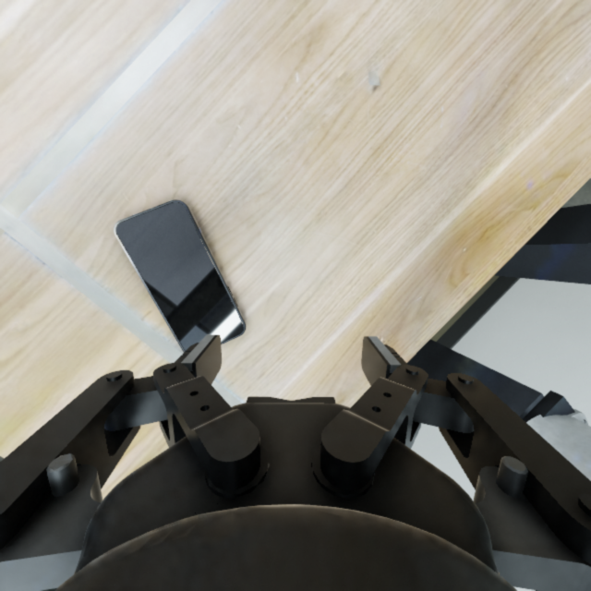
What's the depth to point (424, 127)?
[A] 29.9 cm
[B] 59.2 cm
[A] 29.9 cm
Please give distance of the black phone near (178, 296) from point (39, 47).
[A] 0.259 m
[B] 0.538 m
[A] 0.259 m
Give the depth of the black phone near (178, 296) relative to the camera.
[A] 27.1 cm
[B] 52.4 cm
[A] 27.1 cm
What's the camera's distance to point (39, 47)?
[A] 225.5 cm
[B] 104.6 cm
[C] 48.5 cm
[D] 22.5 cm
[D] 22.5 cm
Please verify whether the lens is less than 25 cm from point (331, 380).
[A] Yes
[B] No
[B] No
